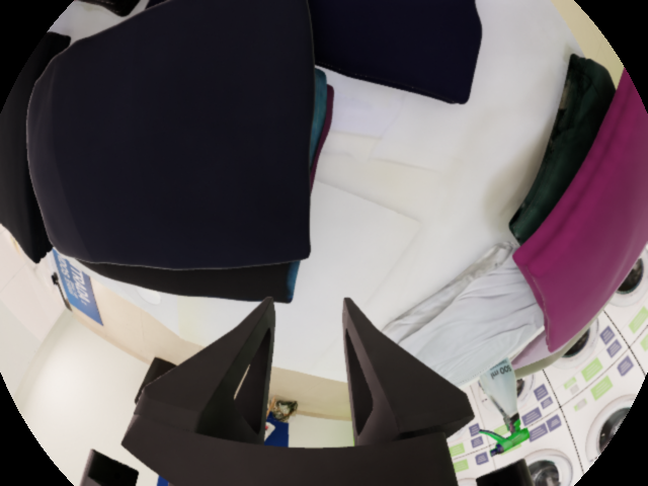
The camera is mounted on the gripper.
**Question:** Tell me if the spray bottle @ <495, 382> is beyond 26 centimetres from the camera. (Y/N)
**Answer:** Y

**Question:** what is distance of the point at <163, 136> to the camera
In centimetres, please.
**Answer:** about 10.5 centimetres

**Question:** the depth at the point at <230, 190>? In centimetres, please.
**Answer:** about 12.9 centimetres

**Question:** What is the distance between the camera and the point at <363, 317>? In centimetres, please.
**Answer:** about 8.8 centimetres

**Question:** is the point at <389, 254> behind the point at <234, 221> depth-wise
(Y/N)
**Answer:** Y

**Question:** How far would I have to move to get from the point at <163, 136> to the spray bottle @ <495, 382> in a straight line? In centimetres, please.
**Answer:** about 61.7 centimetres

**Question:** Q: distance between the point at <363, 317> and the point at <389, 254>? In centimetres, please.
**Answer:** about 14.5 centimetres

**Question:** Range to the point at <255, 246>? In centimetres, please.
**Answer:** about 15.1 centimetres

